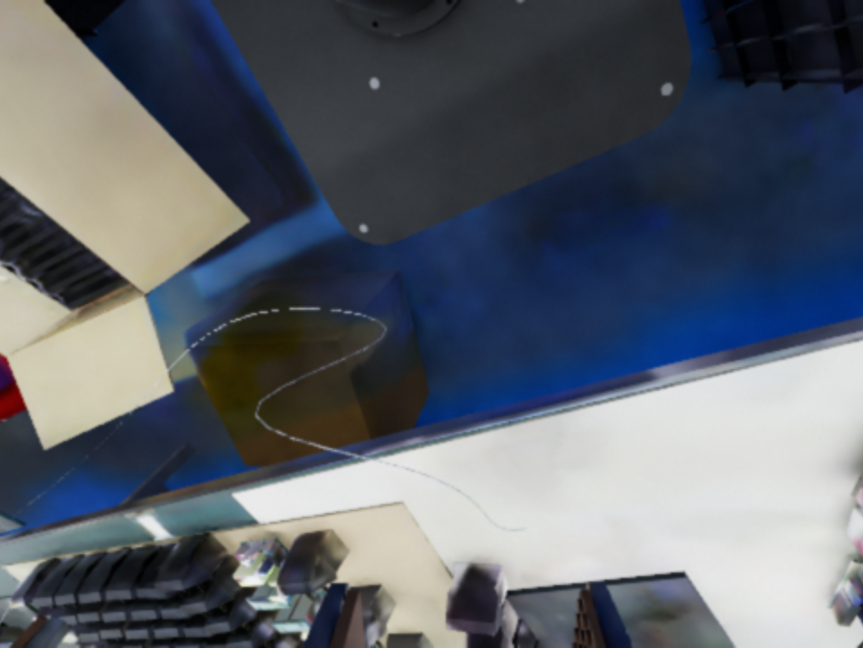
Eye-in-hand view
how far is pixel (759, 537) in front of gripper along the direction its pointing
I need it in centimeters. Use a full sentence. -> For the fingertips to be even with pixel (759, 537), the arm must advance 14.9 cm.
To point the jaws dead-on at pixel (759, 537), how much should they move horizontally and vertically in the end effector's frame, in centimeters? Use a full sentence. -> In the gripper's own frame, pointing the fingers straight at pixel (759, 537) calls for a shift of 19.2 cm to the right and 11.7 cm down.
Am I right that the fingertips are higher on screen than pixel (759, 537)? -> No.
